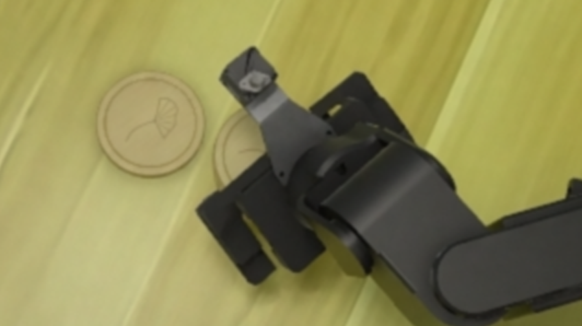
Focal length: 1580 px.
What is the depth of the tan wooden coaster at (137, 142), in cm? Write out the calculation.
True span ≈ 7.7 cm
Edges: (96, 124), (206, 124)
Span in the image = 206 - 96 = 110 px
Depth = focal length × true span / span in the image = 1580 × 7.7 / 110 = 110.6 cm
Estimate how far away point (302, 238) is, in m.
0.995
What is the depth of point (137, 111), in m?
1.111
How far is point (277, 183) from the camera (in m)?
0.983
